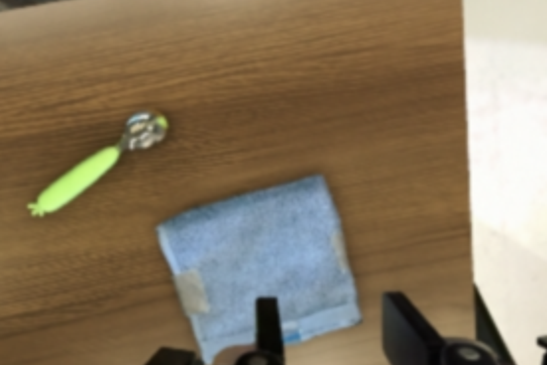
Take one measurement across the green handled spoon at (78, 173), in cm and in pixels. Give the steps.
Actual size ≈ 14.8 cm
Opposite edges: (27, 207), (163, 117)
Size in the image = √((163 − 27)² + (207 − 117)²) = 163 px
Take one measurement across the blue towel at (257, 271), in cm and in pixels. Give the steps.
Actual size ≈ 16.8 cm
Opposite edges: (178, 294), (344, 248)
Size in the image = √((344 − 178)² + (294 − 248)²) = 172 px
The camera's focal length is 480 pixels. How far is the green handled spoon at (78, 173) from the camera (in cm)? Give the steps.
Depth = focal length × actual size / size in the image = 480 × 14.8 / 163 = 43.6 cm
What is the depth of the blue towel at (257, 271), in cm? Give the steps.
Depth = focal length × actual size / size in the image = 480 × 16.8 / 172 = 46.9 cm
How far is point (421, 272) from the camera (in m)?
0.483
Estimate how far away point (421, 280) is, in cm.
48.5
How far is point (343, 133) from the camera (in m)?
0.442
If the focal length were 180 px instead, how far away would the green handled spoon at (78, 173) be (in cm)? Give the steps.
Depth = focal length × actual size / size in the image = 180 × 14.8 / 163 = 16.3 cm
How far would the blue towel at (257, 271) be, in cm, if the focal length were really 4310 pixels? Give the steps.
Depth = focal length × actual size / size in the image = 4310 × 16.8 / 172 = 421.0 cm
